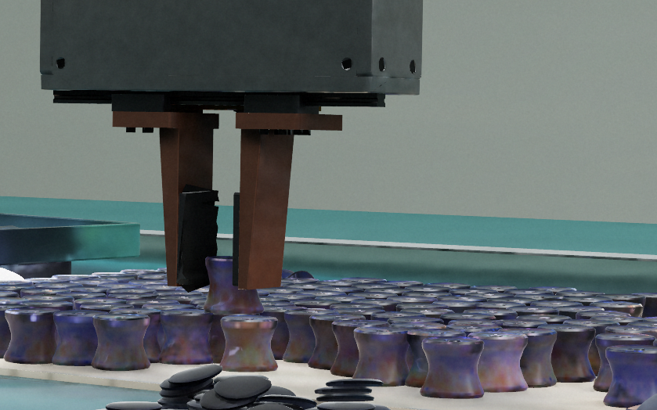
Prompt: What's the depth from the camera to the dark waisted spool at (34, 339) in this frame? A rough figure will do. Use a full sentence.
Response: The camera depth at the dark waisted spool at (34, 339) is 102 cm.

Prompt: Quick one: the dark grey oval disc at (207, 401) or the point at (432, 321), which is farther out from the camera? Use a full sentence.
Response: Of the point at (432, 321) and the dark grey oval disc at (207, 401), the one sitting further away is the point at (432, 321).

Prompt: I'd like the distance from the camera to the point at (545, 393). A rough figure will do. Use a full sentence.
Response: The point at (545, 393) appears at a camera distance of 95 cm.

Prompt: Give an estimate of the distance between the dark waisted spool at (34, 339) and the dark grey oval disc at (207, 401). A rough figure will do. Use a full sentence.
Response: From the dark waisted spool at (34, 339) to the dark grey oval disc at (207, 401) it is 18 cm.

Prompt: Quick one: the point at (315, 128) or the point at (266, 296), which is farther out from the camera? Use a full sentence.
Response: Of the point at (266, 296) and the point at (315, 128), the more distant from the viewpoint is the point at (266, 296).

